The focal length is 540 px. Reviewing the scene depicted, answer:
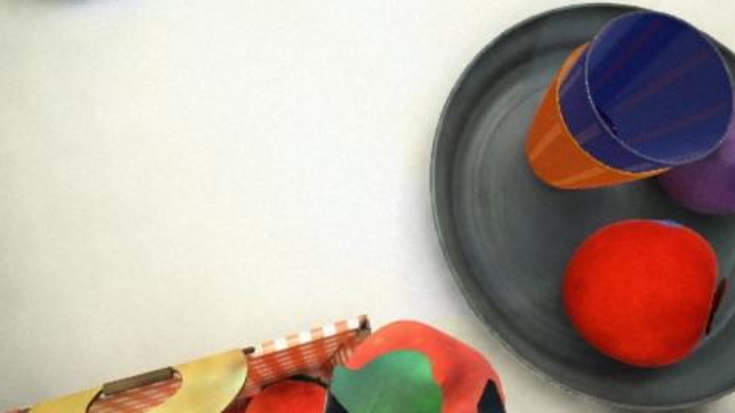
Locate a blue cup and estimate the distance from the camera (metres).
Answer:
[632, 114], 0.314 metres

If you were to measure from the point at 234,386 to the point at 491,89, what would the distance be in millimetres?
248

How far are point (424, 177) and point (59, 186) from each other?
0.714 ft

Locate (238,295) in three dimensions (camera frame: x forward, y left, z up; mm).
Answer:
(319, 75, -52)

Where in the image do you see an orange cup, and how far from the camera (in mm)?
(554, 137), 283 mm

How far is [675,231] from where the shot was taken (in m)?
0.27

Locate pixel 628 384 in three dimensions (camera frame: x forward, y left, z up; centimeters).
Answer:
(31.0, -15.2, -10.4)

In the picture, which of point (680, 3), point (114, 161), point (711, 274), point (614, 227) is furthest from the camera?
point (680, 3)

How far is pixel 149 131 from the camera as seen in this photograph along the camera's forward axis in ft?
1.10

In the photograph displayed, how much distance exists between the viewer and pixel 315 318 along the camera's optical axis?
12.63 inches

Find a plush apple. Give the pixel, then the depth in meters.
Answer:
[626, 283], 0.266 meters

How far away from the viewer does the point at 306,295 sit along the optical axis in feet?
1.06

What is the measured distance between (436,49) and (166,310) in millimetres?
238

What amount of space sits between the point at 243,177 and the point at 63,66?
0.425 ft

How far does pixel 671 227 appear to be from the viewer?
276mm

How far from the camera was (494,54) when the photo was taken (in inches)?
13.34

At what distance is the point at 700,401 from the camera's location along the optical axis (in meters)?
0.29

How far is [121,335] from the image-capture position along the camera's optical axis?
30.9 centimetres

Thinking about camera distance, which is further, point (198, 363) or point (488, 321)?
point (488, 321)

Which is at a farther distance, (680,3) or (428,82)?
(680,3)
